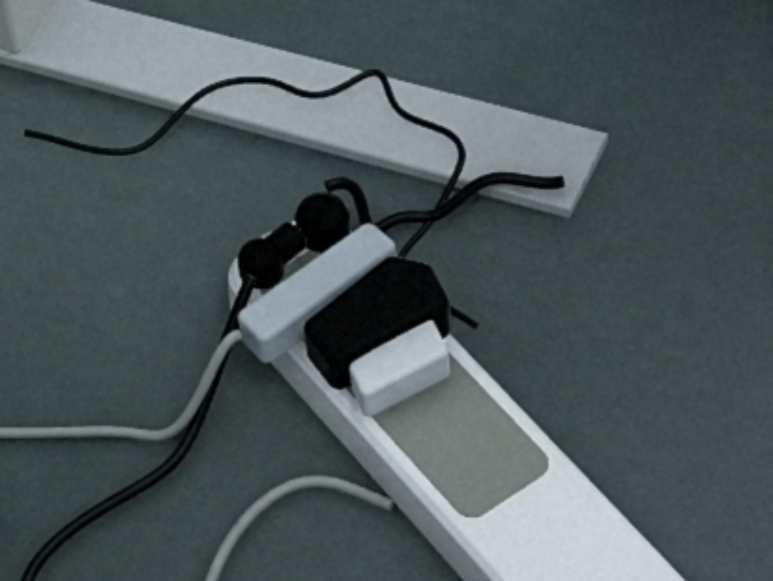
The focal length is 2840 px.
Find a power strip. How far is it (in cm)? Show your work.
Location: (470, 503)
Opposite edges: (402, 509), (516, 404)
Apparent span = √((516 − 402)² + (509 − 404)²) = 155 px
Actual span ≈ 7.9 cm
Distance = focal length × actual span ÷ apparent span = 2840 × 7.9 ÷ 155 = 144.7 cm
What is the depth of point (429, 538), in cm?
144.4
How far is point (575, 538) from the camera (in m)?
1.402
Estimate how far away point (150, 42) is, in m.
1.686
